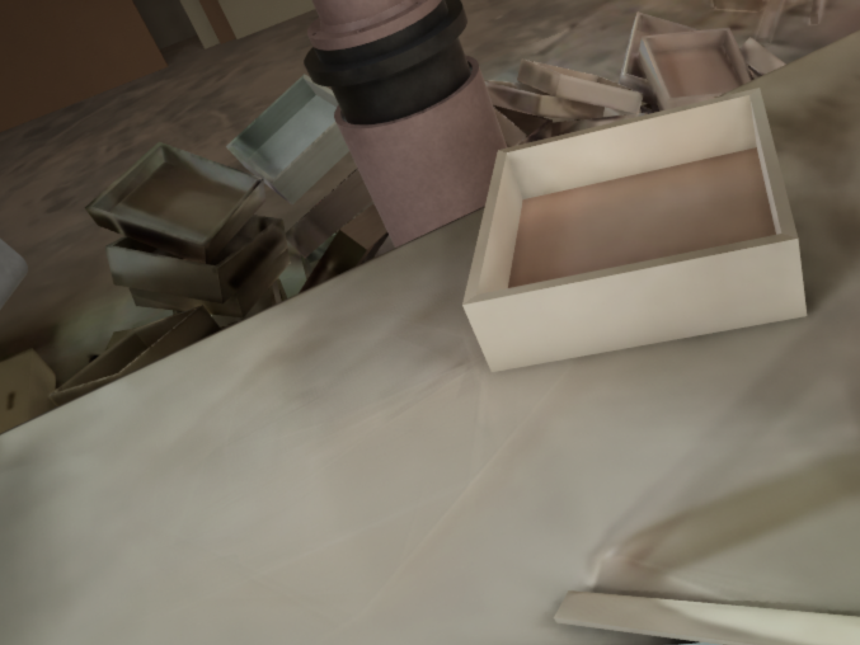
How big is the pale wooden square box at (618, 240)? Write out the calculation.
Physical span ≈ 20.1 cm
Endpoints: (468, 276), (788, 200)
Span in pixels = √((788 - 468)² + (276 - 200)²) = 329 px
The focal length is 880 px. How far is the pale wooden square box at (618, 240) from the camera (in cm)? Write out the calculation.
Distance = focal length · physical span / span in pixels = 880 · 20.1 / 329 = 53.8 cm
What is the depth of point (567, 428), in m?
0.518
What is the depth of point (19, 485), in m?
0.635
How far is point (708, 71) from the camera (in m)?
1.924
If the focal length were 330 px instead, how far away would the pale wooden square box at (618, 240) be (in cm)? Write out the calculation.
Distance = focal length · physical span / span in pixels = 330 · 20.1 / 329 = 20.2 cm
